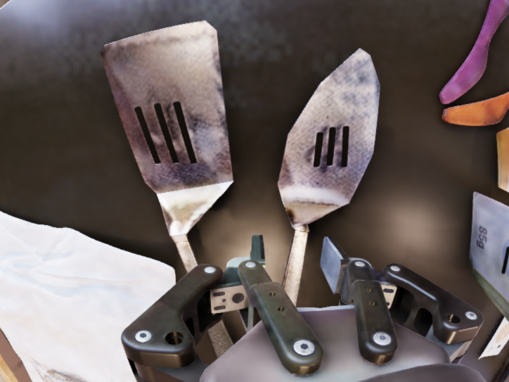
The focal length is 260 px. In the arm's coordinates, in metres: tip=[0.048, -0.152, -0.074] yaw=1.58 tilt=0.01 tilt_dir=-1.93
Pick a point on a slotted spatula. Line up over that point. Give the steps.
Slotted spatula: at (300, 192)
Spot straight below the gripper: (289, 241)
Offset right in the image ~ 0.003 m
Offset up in the image ~ 0.036 m
Image right, in the arm's axes = (cos(yaw), sin(yaw)) = (cos(1.58), sin(1.58)) = (-0.009, 1.000)
Image up, in the arm's axes = (-sin(yaw), cos(yaw)) = (-1.000, -0.009)
Move = offset right * image right + offset up * image up = 0.003 * (-0.009, 1.000) + 0.036 * (-1.000, -0.009) = (-0.036, 0.003) m
New position = tip + move = (0.048, -0.152) + (-0.036, 0.003) = (0.012, -0.149) m
Length of the move = sqrt((-0.036)**2 + 0.003**2) = 0.036 m
Already lined up (within 0.02 m)? 0.036 >= 0.02, so no
